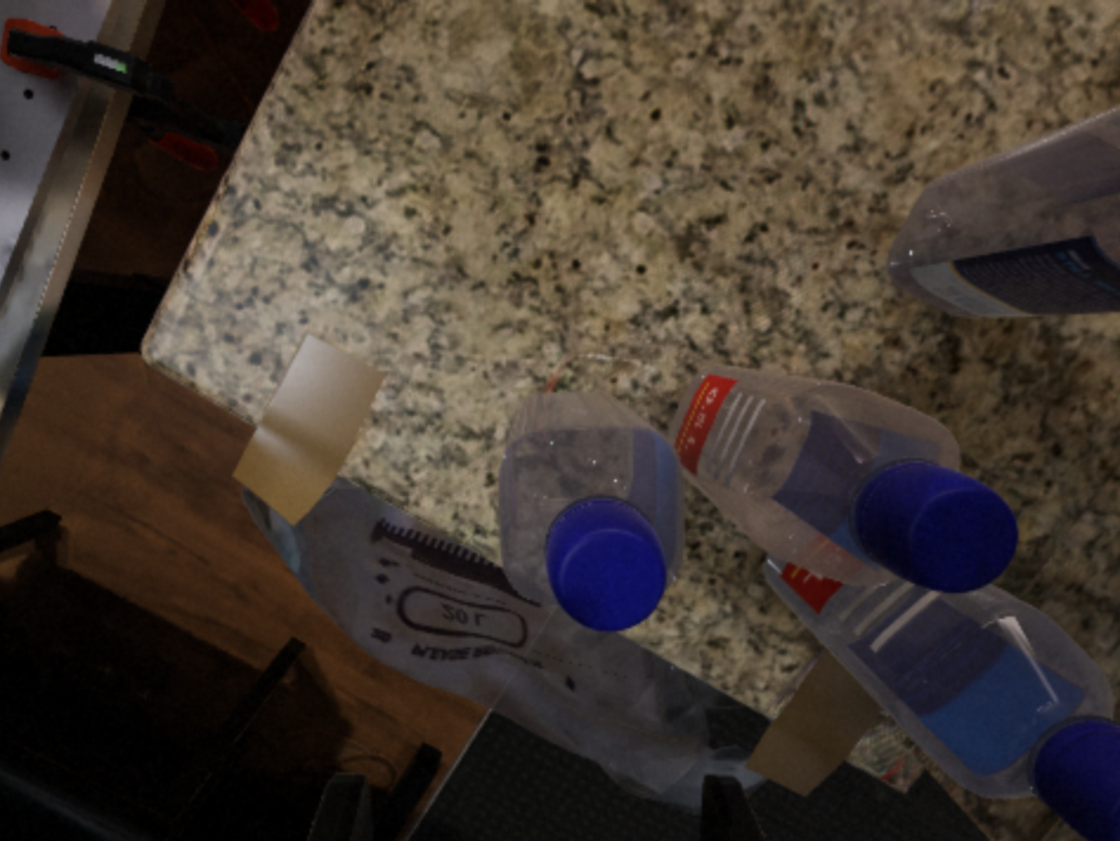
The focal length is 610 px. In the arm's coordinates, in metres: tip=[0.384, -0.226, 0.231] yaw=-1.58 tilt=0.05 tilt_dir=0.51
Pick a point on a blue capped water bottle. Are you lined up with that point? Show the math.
Blue capped water bottle: pixel (551, 461)
Spot straight below the gripper: (535, 517)
Error right in the image ≈ 0.005 m
Error up in the image ≈ 0.061 m
Image right, in the arm's axes = (cos(yaw), sin(yaw)) = (cos(-1.58), sin(-1.58)) = (-0.009, -1.000)
Image up, in the arm's axes = (-sin(yaw), cos(yaw)) = (1.000, -0.009)
Move = error right * image right + error up * image up = 0.005 * (-0.009, -1.000) + 0.061 * (1.000, -0.009) = (0.061, -0.006) m
New position = tip + move = (0.384, -0.226) + (0.061, -0.006) = (0.445, -0.232) m
Length of the move = sqrt(0.061^2 + (-0.006)^2) = 0.061 m
Lined up (within 0.02 m)? 0.061 >= 0.02, so no
